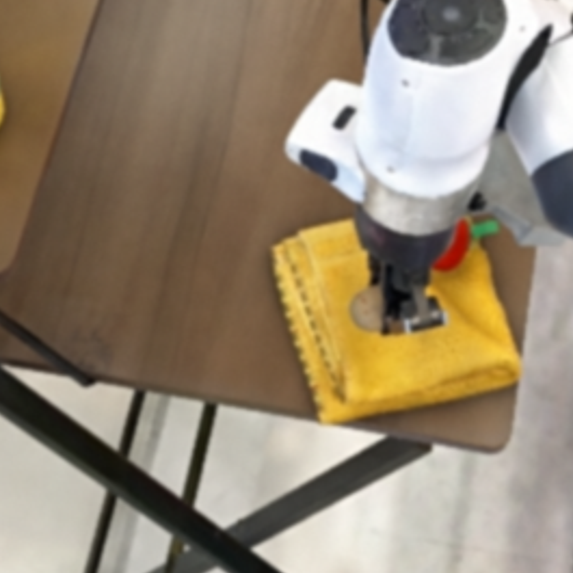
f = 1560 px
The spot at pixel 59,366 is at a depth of 1.26 meters.
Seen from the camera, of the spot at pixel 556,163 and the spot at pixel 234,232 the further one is the spot at pixel 234,232.
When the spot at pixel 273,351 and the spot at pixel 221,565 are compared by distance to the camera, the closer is the spot at pixel 273,351.
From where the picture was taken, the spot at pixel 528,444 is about 2.04 meters away.
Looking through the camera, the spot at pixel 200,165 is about 1.38 meters away.
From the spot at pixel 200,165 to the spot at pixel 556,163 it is 0.50 meters.
